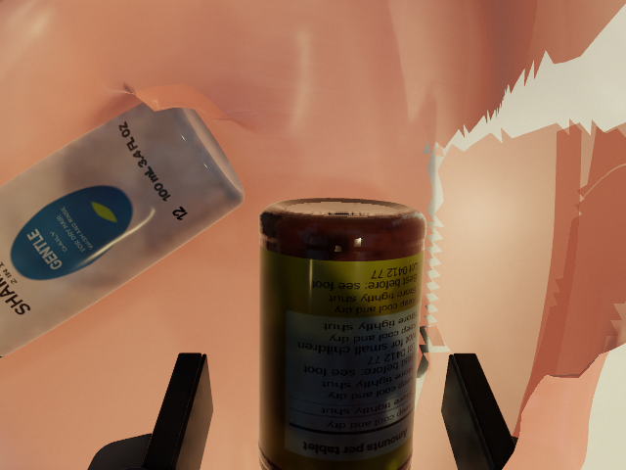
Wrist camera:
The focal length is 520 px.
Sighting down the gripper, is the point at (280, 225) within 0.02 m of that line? No
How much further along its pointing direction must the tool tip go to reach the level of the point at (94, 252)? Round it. About 0.02 m
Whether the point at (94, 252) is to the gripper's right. No
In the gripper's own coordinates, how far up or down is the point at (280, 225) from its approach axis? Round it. Up by 0.04 m
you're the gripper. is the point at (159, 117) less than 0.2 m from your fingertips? Yes
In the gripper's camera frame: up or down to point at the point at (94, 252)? Up
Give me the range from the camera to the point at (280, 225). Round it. About 0.14 m
